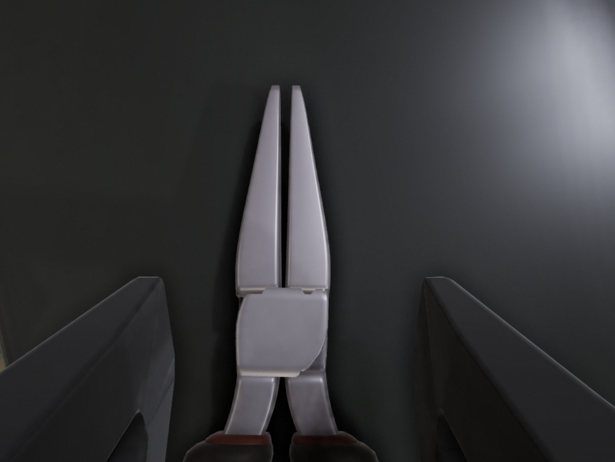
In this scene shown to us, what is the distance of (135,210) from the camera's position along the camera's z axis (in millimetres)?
107

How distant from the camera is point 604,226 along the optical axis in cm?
10.6

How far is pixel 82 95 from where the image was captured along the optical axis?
110 millimetres

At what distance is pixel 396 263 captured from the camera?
0.345 feet

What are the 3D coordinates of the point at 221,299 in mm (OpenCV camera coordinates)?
(-13, 10, 104)

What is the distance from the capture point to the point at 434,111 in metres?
0.110

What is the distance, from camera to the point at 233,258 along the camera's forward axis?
105 mm

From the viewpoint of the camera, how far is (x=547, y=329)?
10.3 centimetres

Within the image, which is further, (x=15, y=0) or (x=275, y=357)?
(x=15, y=0)

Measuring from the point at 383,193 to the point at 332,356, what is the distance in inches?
1.03

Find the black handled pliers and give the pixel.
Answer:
(265, 334)

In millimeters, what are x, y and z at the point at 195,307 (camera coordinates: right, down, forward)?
(-17, 11, 104)

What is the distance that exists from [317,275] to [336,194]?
1.8cm

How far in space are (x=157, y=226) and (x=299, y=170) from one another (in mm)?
24

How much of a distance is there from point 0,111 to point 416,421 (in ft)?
0.261

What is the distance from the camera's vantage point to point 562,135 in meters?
0.109
